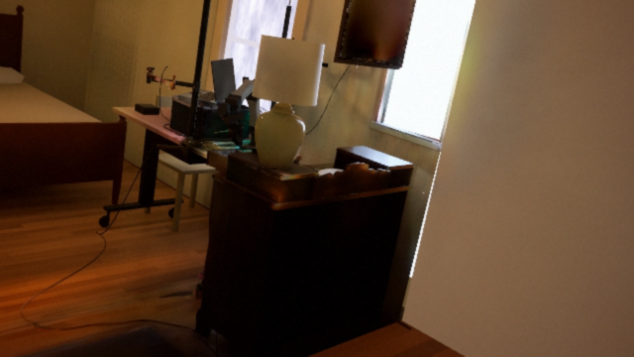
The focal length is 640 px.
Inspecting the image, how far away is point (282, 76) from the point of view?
269.9 cm

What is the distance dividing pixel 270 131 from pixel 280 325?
0.956 metres

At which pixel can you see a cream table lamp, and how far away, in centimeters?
(279, 153), 282.1 centimeters

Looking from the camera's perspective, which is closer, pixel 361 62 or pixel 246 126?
pixel 361 62

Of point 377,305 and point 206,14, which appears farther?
point 377,305

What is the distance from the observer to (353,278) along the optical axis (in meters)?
3.384

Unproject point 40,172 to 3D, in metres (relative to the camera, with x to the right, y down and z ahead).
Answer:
(-1.887, -0.044, 4.344)

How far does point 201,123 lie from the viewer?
142.43 inches

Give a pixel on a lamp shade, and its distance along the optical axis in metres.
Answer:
(295, 77), 2.704 metres

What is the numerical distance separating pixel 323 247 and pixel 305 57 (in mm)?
952

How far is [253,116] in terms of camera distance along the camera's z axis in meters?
3.526

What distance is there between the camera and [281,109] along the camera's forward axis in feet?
9.265

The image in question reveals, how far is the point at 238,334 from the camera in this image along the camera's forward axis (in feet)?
9.966

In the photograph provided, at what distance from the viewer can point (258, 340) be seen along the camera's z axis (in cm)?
297.6

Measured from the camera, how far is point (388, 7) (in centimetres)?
286.2

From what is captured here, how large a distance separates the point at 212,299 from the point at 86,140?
196.0 centimetres

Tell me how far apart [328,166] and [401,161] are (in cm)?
41.7

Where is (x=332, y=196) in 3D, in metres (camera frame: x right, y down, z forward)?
(0.073, 0.087, 3.029)

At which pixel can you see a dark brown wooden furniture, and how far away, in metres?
[301,183], 2.864 metres

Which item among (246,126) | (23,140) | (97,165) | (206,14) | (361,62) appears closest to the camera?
(361,62)
